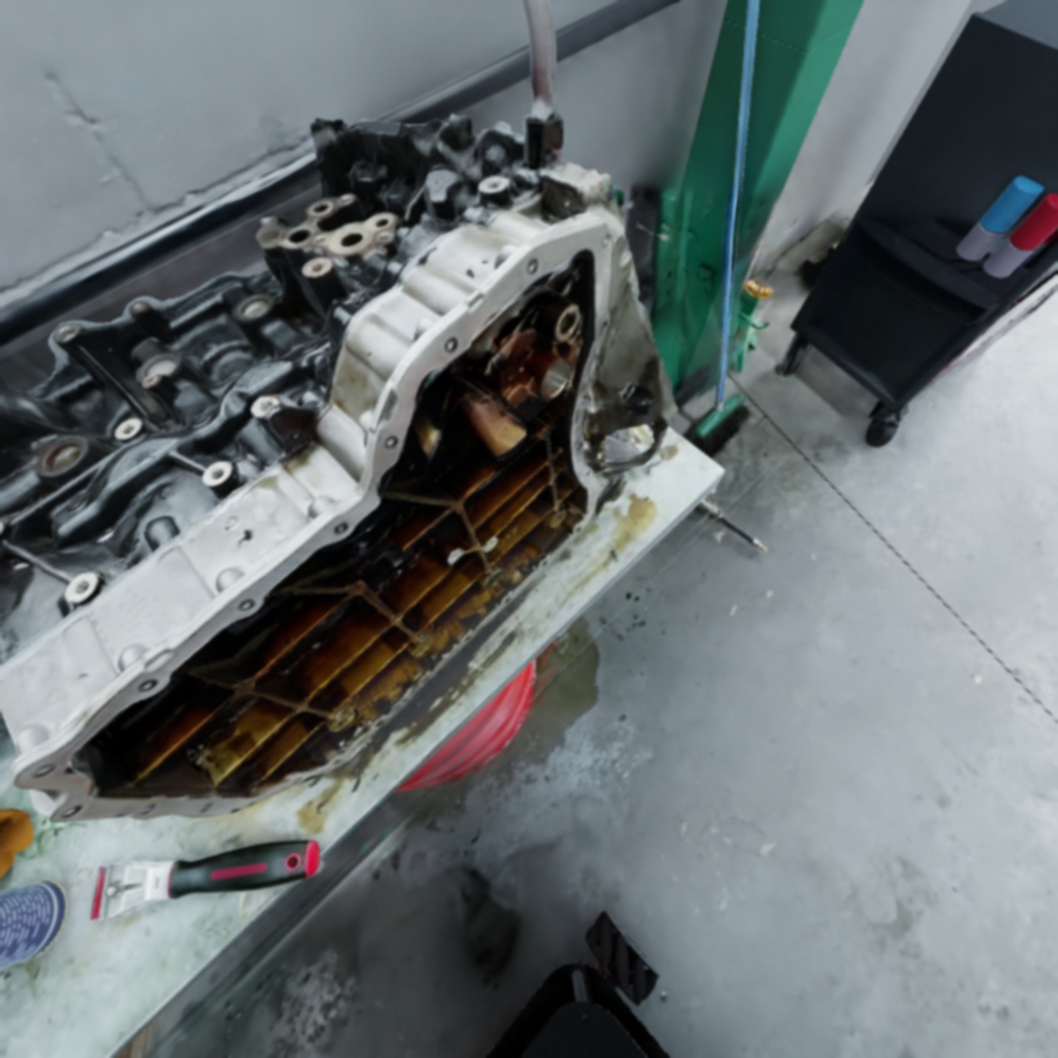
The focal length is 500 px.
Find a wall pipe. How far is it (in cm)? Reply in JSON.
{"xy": [98, 267], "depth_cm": 50.1}
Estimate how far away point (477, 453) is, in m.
0.355
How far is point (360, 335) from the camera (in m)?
0.265
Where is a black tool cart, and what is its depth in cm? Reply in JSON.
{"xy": [987, 243], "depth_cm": 108.3}
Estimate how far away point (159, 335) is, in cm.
41.9
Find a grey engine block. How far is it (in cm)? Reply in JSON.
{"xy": [400, 481], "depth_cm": 30.2}
